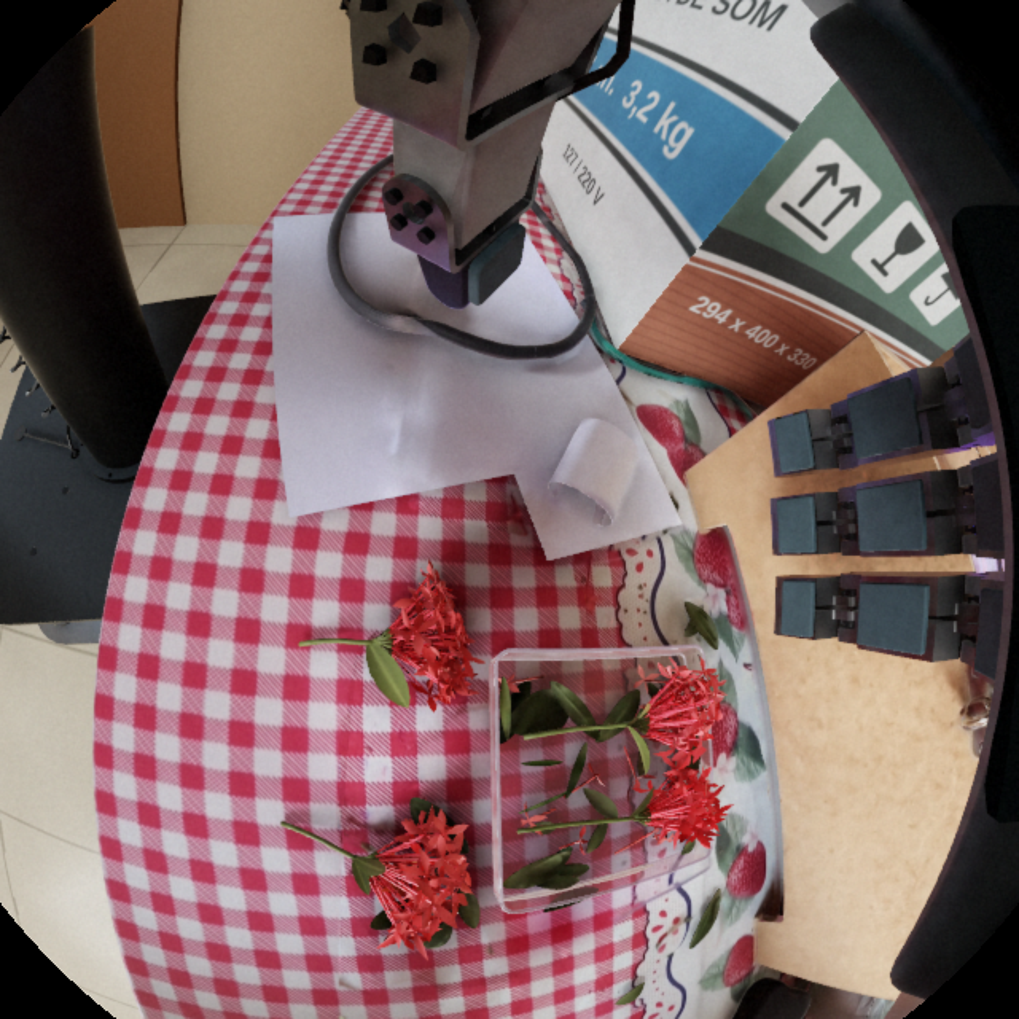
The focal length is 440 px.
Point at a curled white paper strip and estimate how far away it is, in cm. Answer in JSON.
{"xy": [609, 470], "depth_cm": 22.5}
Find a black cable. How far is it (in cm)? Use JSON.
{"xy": [491, 347], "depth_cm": 23.8}
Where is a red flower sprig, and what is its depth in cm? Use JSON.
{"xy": [398, 647], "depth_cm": 16.5}
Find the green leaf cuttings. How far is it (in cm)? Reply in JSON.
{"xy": [554, 704], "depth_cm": 17.8}
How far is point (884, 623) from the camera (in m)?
0.106
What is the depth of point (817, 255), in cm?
20.3
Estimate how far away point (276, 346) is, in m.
0.208
